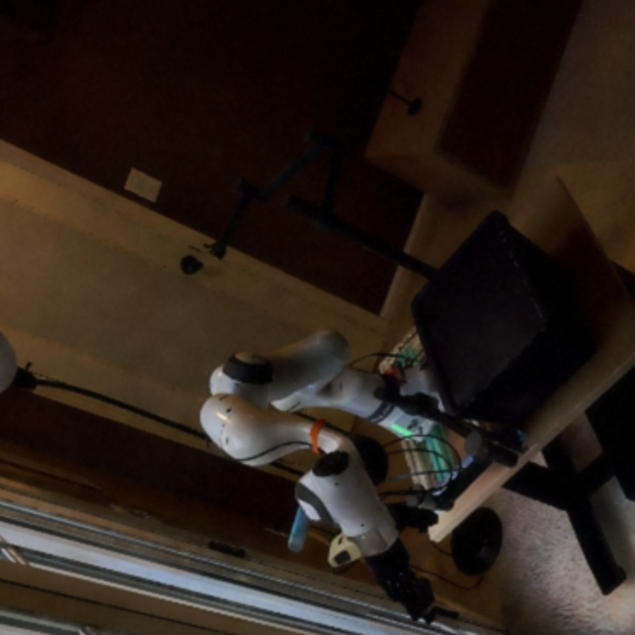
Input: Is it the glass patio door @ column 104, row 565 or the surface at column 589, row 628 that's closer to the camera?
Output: The glass patio door @ column 104, row 565.
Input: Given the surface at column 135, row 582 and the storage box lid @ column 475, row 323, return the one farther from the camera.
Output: The storage box lid @ column 475, row 323.
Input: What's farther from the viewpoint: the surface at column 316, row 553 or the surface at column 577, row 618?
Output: The surface at column 316, row 553.
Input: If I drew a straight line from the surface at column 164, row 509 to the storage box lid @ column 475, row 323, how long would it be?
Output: 1.28 metres.
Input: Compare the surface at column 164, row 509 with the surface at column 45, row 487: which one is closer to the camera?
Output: The surface at column 45, row 487.
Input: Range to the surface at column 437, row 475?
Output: 2.50 metres.
